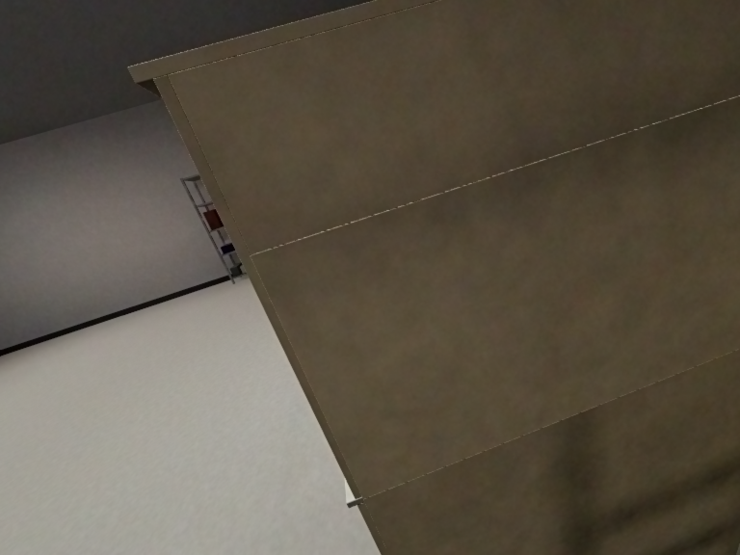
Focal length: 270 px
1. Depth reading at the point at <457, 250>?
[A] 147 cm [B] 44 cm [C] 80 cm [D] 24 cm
[D]
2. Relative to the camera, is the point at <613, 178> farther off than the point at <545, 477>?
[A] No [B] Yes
[A]
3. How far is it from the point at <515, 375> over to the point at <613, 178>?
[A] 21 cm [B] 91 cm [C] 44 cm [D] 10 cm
[A]
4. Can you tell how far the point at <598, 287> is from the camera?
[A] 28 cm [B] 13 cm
[A]
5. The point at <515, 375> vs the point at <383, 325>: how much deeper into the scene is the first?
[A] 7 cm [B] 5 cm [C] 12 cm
[B]
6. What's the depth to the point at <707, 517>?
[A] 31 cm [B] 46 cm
[B]
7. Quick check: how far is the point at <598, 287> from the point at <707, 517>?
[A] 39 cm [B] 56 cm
[B]
